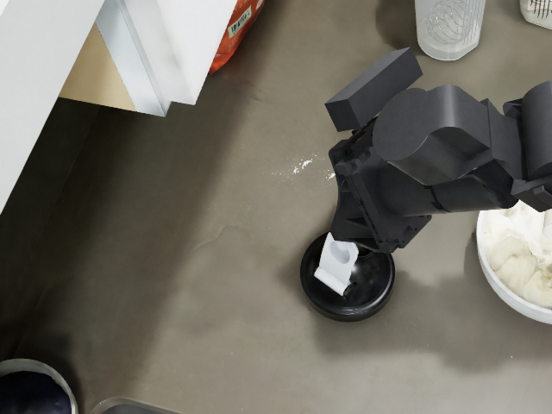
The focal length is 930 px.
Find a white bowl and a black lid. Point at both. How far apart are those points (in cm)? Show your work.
White bowl: pixel (504, 291), depth ≈ 84.8 cm
Black lid: pixel (370, 283), depth ≈ 90.7 cm
Offset across the image ≈ 11.6 cm
Depth offset = 90.7 − 84.8 = 5.9 cm
Distance = √(offset across the image² + depth offset²) = √(11.6² + 5.9²) = 13.0 cm
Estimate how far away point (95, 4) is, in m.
0.39
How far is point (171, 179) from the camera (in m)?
1.03
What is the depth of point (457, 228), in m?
0.96
